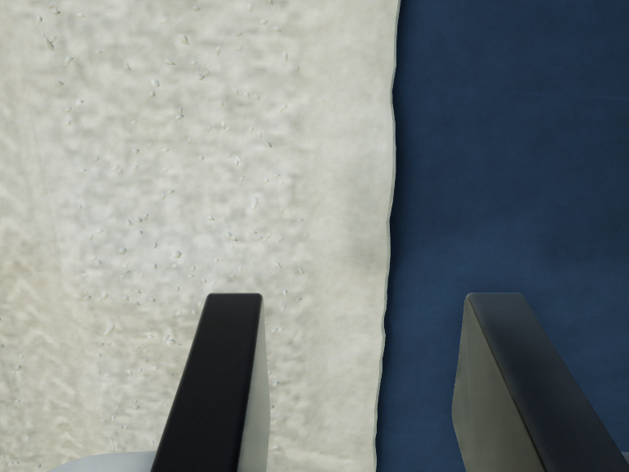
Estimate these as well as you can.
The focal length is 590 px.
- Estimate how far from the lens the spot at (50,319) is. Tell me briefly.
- Close to 11.1 centimeters.
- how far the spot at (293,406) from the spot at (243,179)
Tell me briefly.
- approx 4.8 centimeters
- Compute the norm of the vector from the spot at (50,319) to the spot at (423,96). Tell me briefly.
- About 7.9 centimeters.
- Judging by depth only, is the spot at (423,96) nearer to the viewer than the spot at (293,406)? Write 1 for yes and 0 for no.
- 1
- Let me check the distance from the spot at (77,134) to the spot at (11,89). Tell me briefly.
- Estimated: 1.2 centimeters.
